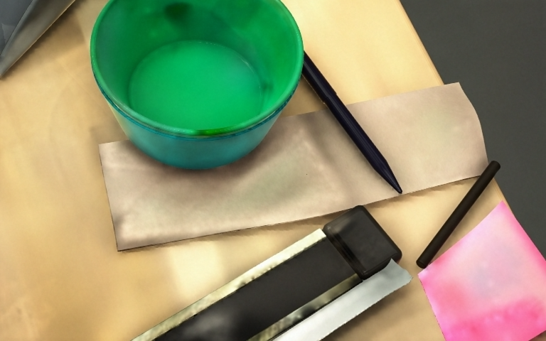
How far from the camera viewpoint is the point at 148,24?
0.729 m

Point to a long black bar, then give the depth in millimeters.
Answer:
(339, 263), 678 millimeters

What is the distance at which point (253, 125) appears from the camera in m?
0.668

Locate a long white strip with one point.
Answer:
[390,278]

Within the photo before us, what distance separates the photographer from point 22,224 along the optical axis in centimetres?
68.6

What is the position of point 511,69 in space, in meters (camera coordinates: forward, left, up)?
(2.029, -0.393, 0.167)

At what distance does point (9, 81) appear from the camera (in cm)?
73.4

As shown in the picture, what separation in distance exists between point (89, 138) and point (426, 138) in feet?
0.656

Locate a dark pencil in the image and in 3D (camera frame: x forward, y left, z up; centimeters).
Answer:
(429, 255), at (69.3, -8.8, -4.8)

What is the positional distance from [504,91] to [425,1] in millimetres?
213

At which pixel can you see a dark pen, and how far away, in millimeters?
[379,165], 715 millimeters

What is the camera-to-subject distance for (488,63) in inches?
79.93

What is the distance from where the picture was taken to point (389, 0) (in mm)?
793

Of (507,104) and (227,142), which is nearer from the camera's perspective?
(227,142)

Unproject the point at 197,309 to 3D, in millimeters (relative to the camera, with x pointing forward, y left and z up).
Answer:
(653, 40, -74)

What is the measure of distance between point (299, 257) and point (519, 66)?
56.25 inches

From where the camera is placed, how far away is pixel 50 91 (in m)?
0.733

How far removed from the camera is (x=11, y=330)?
0.654 m

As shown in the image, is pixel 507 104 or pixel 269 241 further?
pixel 507 104

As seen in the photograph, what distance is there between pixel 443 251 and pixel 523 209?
122.9cm

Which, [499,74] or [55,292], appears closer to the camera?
[55,292]
